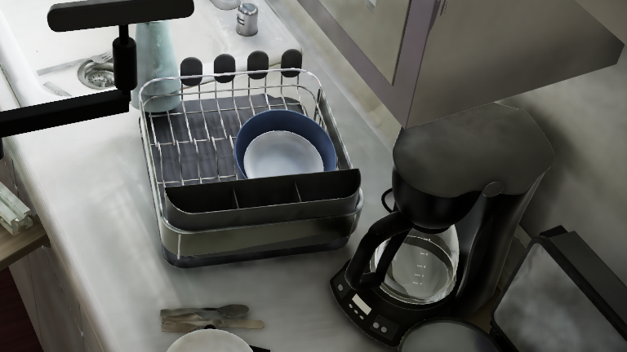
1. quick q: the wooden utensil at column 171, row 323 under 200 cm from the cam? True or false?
true
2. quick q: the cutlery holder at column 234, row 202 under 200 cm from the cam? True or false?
true
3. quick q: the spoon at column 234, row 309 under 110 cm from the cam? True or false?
false
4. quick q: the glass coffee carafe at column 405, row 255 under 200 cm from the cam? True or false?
true
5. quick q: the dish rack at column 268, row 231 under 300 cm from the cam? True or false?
true
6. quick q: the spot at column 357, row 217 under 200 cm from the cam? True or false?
true
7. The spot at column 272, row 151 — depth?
about 163 cm
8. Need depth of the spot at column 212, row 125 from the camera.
about 176 cm
